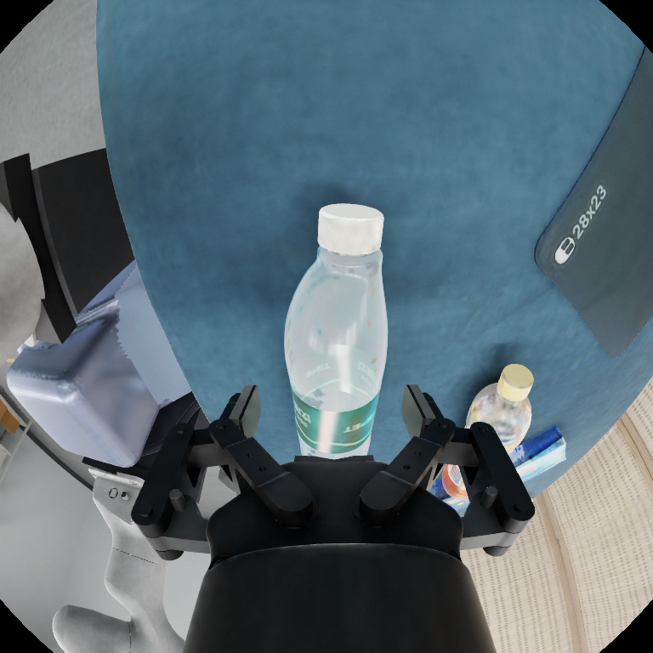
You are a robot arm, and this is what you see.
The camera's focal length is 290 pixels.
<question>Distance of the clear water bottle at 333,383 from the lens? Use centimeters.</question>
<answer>15.5 centimeters</answer>
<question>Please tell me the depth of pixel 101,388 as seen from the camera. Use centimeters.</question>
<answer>30.6 centimeters</answer>
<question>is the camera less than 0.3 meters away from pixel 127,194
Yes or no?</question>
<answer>yes</answer>
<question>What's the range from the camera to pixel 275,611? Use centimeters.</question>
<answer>3.2 centimeters</answer>
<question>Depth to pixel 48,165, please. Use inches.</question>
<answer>5.2 inches</answer>
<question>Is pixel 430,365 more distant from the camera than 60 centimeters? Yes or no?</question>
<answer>no</answer>
